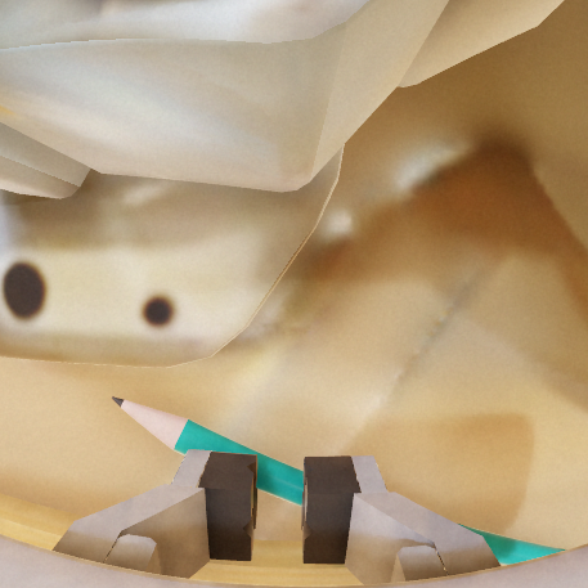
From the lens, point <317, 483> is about 71mm away.
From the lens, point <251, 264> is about 72mm away.
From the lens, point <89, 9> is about 21mm away.
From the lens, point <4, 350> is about 73mm away.
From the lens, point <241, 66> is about 25mm away.
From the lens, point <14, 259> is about 71mm away.
